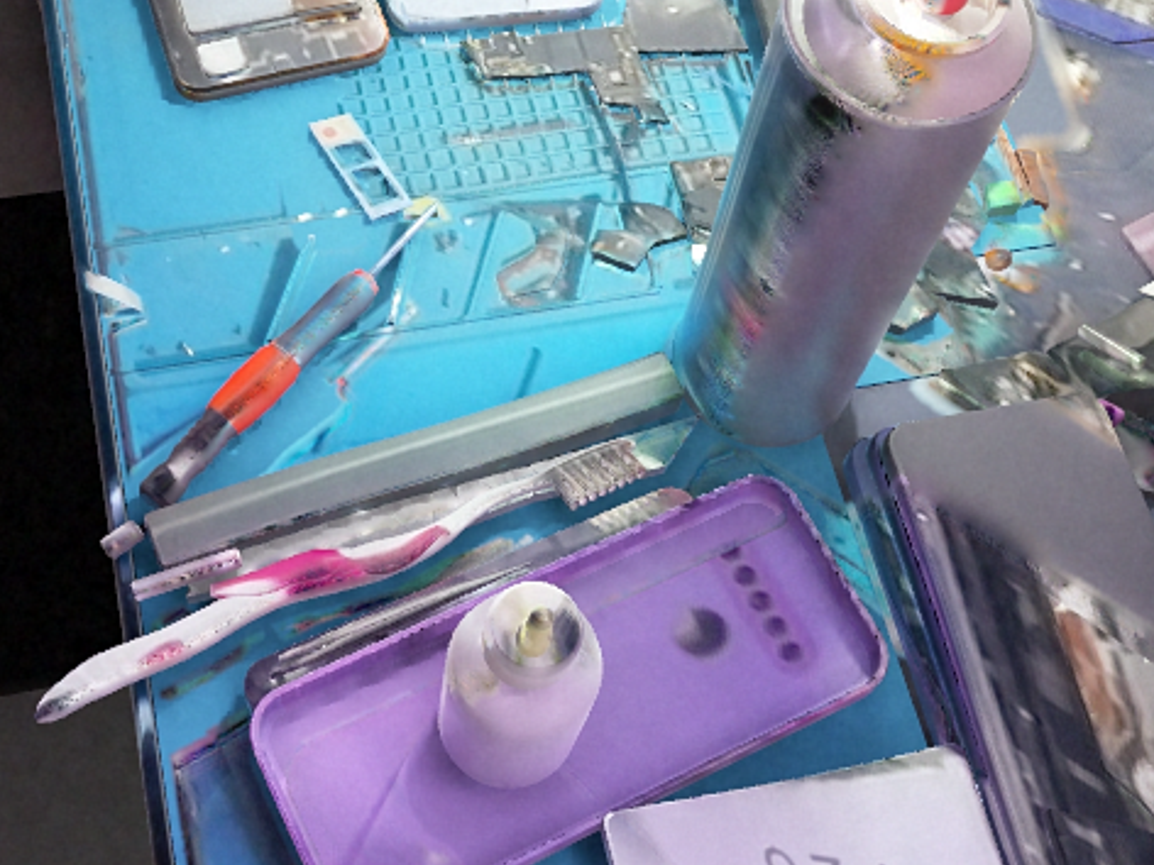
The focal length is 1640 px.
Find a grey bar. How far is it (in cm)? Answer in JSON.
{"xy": [421, 485], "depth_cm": 47.2}
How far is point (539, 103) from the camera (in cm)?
55.4
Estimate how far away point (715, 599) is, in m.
0.47
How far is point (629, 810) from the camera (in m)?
0.42
